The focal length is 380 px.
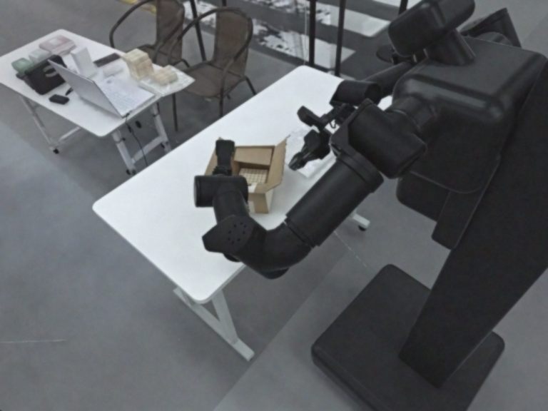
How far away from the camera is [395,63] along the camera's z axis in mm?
1204

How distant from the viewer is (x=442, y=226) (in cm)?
88.2

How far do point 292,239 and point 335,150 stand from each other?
0.611ft

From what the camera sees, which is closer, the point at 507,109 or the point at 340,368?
the point at 507,109

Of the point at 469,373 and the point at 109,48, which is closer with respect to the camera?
the point at 469,373

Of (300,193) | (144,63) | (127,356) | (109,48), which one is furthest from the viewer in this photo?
(109,48)

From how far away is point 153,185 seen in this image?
138.3cm

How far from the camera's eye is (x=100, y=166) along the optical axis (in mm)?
2656

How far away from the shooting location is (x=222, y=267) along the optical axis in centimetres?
112.9

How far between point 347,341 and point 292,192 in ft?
2.207

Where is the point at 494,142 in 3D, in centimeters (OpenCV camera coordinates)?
(38.3, -11.0, 66.1)

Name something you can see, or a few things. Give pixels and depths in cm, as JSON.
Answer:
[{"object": "tall white box", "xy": [86, 63], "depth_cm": 207.5}, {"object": "checkered boxes", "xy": [140, 56], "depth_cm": 199.6}, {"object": "chair", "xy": [232, 36], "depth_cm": 258.4}, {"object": "tissue pack", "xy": [56, 43], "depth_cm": 230.5}, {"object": "laptop", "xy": [118, 91], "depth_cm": 198.5}]

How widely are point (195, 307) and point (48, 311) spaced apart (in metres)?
0.788

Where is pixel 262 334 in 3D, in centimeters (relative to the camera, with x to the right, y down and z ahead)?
(-5.3, 61.3, 181.0)

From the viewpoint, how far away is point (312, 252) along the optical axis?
6.882 feet

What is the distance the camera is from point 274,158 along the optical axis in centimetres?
126.8

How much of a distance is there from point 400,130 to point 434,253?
5.223 feet

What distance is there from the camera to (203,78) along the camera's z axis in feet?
8.393
